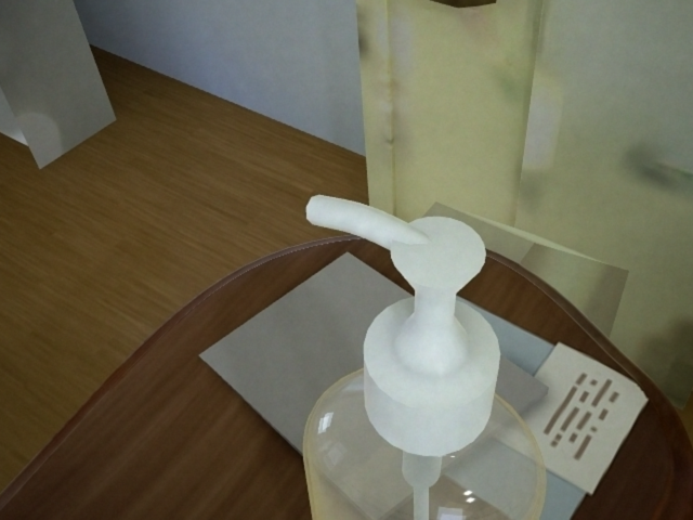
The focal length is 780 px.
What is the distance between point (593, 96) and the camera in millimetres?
1247

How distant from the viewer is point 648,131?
1.228 m

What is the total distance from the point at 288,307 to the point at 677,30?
0.856 meters

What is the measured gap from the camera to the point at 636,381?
17.88 inches

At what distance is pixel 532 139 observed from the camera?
54.39 inches

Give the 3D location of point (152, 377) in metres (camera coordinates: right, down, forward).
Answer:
(-0.119, 0.072, 0.479)

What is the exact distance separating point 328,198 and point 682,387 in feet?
5.109

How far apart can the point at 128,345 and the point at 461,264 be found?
175.4 cm

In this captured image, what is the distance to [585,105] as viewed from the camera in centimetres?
126.8

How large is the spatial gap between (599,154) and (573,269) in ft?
2.048

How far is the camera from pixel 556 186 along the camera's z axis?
1.420 meters

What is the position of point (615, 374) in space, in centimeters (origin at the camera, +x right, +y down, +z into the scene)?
(16.0, 6.8, 45.7)

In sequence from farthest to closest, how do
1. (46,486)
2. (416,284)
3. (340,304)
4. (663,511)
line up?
1. (340,304)
2. (46,486)
3. (663,511)
4. (416,284)

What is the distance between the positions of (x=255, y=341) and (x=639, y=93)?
925 mm

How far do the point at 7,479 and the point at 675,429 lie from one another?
1515 millimetres

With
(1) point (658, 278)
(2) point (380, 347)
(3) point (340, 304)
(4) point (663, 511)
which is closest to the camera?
(2) point (380, 347)

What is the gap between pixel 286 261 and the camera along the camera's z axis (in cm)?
53.8

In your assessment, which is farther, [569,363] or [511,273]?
[511,273]

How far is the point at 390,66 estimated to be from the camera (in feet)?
4.951

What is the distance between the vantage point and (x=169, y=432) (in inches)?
17.80

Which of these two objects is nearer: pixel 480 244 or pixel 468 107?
pixel 480 244

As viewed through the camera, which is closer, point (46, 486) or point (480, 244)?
point (480, 244)

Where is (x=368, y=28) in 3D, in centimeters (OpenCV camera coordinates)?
(4.2, -43.8, 147.0)
